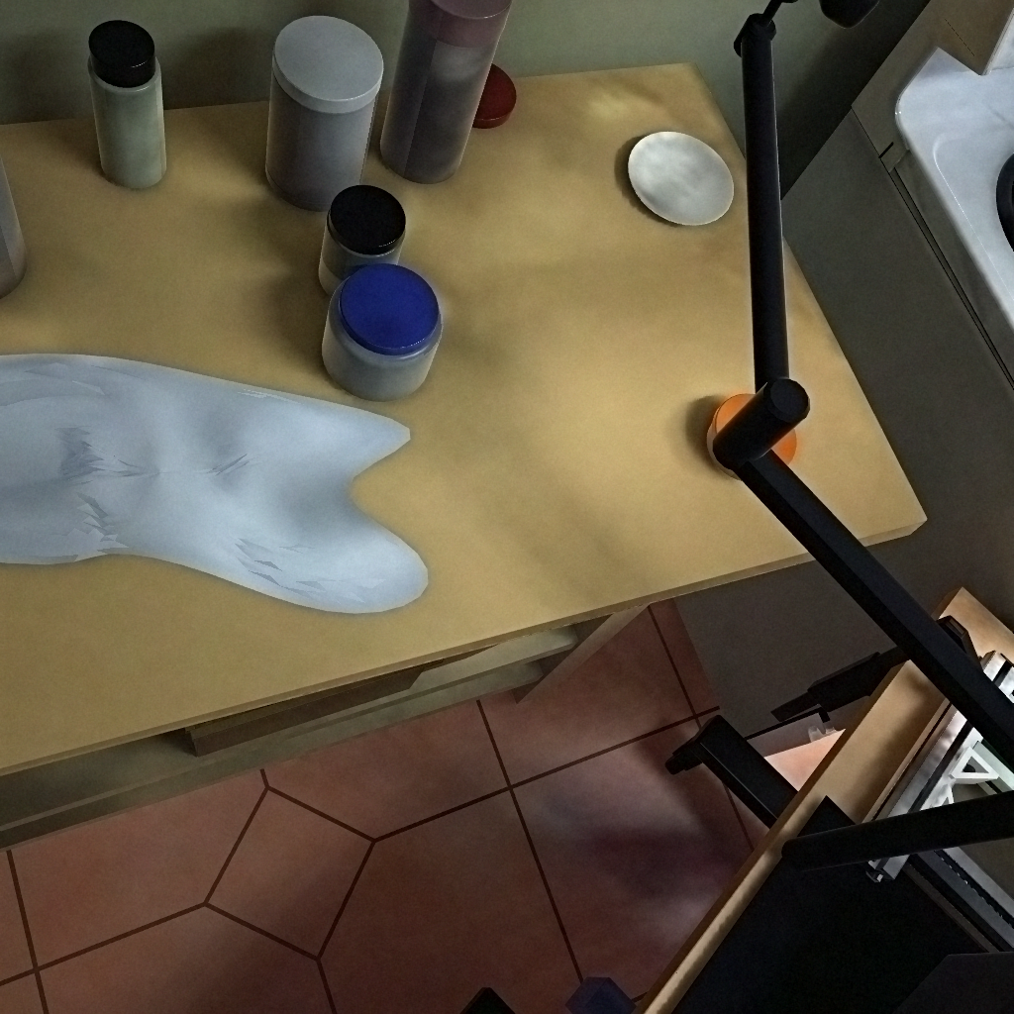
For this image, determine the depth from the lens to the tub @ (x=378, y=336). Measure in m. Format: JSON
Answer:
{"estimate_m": 0.792}
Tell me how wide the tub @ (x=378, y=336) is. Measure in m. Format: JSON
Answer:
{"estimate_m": 0.088}
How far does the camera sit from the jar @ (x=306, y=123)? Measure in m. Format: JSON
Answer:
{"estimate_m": 0.814}
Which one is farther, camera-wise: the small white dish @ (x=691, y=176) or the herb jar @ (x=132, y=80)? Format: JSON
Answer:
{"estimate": "small white dish"}
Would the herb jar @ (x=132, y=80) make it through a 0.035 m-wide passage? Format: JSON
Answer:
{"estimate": false}
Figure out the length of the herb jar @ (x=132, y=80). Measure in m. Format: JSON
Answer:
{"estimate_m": 0.136}
